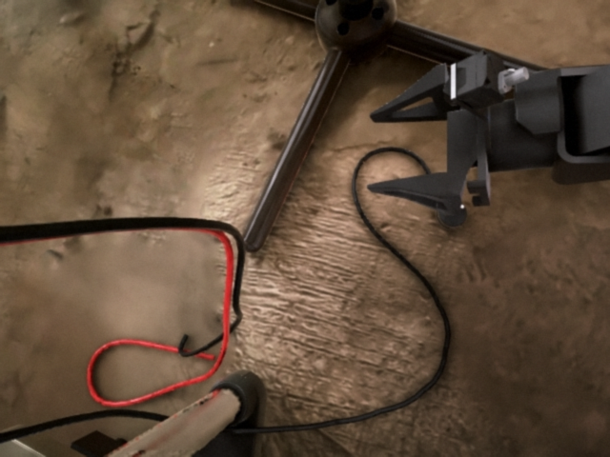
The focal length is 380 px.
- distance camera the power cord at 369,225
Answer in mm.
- 484 millimetres
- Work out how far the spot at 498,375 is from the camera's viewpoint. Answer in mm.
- 439 millimetres
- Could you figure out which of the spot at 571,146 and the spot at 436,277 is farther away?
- the spot at 436,277
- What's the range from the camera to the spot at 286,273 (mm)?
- 506 millimetres
